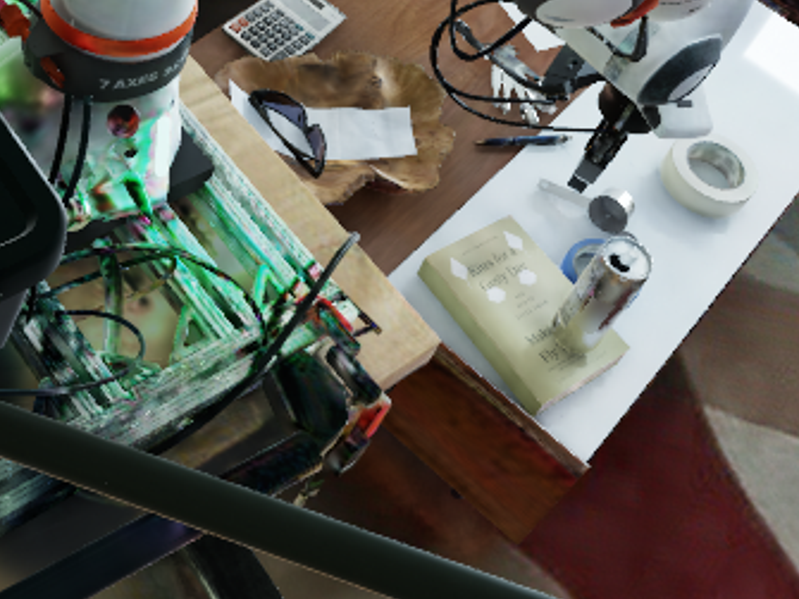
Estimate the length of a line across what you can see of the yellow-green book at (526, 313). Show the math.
Physical size: about 21.4 cm
Endpoints: (463, 236), (584, 385)
Size in pixels = sqrt((584 - 463)^2 + (385 - 236)^2) = 192 px
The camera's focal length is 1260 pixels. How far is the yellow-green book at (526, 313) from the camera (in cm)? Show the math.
Depth = focal length * physical size / size in pixels = 1260 * 21.4 / 192 = 140.4 cm
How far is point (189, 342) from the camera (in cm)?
100.1
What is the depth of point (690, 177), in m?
1.608
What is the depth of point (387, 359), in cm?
103.5
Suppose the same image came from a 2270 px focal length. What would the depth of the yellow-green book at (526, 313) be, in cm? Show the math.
Depth = focal length * physical size / size in pixels = 2270 * 21.4 / 192 = 253.0 cm
